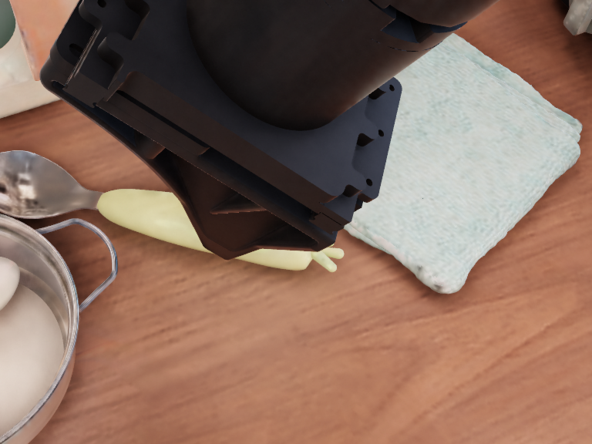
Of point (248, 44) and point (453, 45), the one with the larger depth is point (453, 45).
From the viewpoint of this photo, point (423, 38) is 19.5 cm away.
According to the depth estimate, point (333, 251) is 32.2 cm from the camera.
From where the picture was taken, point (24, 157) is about 34.8 cm away.
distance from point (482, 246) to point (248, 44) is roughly 16.1 cm
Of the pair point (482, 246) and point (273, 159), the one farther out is point (482, 246).
